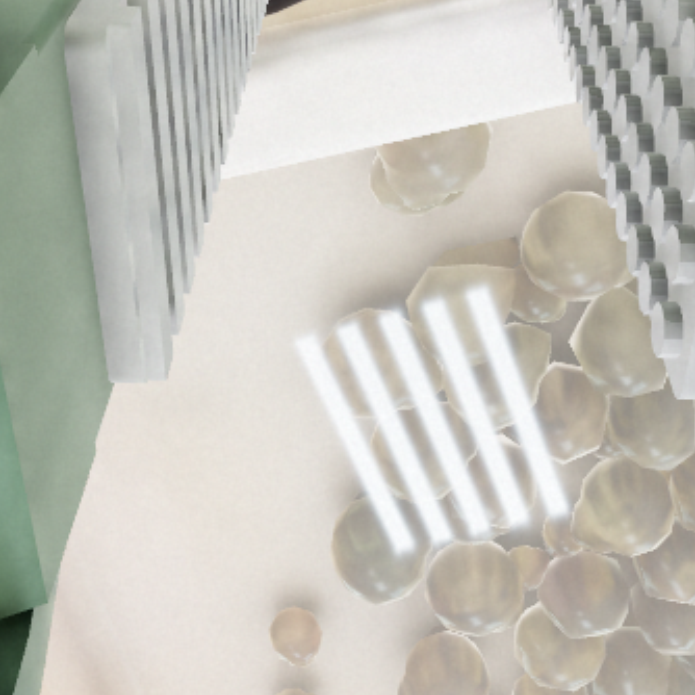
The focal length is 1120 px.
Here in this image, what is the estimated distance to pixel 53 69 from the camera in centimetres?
5.0

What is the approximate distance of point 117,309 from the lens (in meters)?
0.060

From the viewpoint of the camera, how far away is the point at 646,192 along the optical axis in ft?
0.218

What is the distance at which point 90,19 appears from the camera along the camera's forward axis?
52mm

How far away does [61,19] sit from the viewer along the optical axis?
5.1 centimetres

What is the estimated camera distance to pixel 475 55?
0.465 ft

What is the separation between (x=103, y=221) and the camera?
2.25 inches
